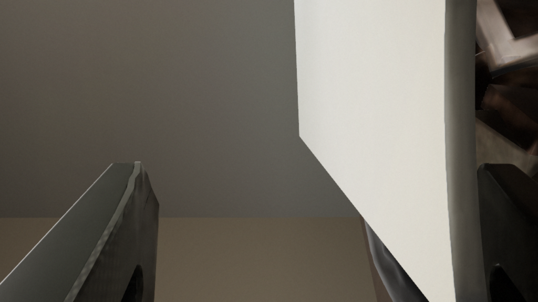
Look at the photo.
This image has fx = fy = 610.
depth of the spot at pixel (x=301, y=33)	8.3 centimetres
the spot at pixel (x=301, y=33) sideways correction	left by 0.2 centimetres
